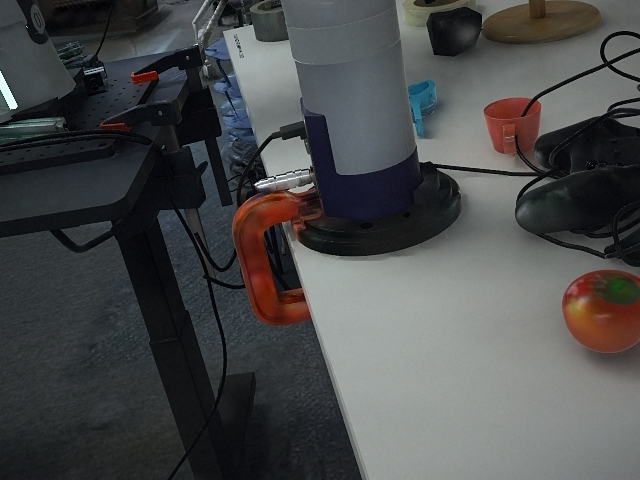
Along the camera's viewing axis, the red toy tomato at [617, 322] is 535 mm out.
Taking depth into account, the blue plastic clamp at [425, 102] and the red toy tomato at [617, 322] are 503 mm apart.
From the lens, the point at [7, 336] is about 2161 mm away.
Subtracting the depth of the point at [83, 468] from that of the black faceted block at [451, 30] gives -538 mm.
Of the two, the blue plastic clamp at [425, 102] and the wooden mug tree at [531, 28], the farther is the wooden mug tree.
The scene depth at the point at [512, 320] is 614 mm.
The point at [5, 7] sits 1041 mm from the camera.
